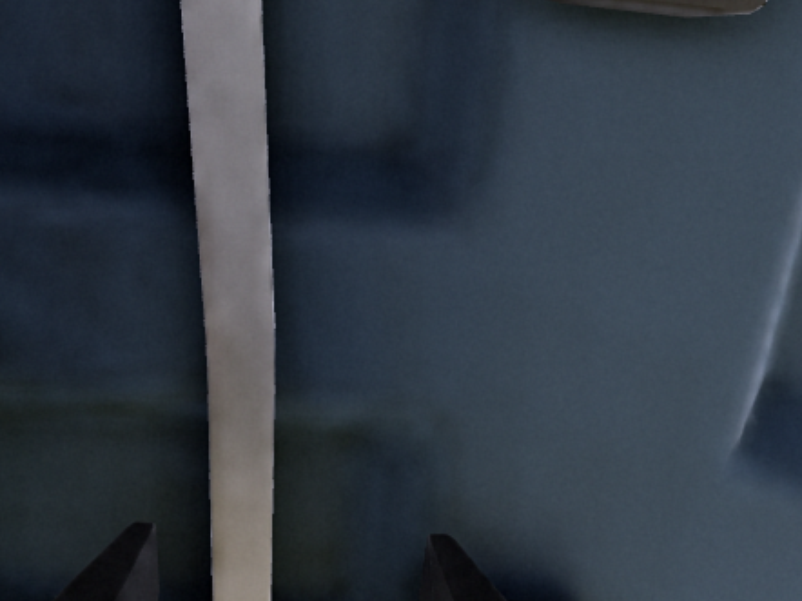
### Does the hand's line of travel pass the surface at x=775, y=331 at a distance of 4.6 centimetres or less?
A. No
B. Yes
A

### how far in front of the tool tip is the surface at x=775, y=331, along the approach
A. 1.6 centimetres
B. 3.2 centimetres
B

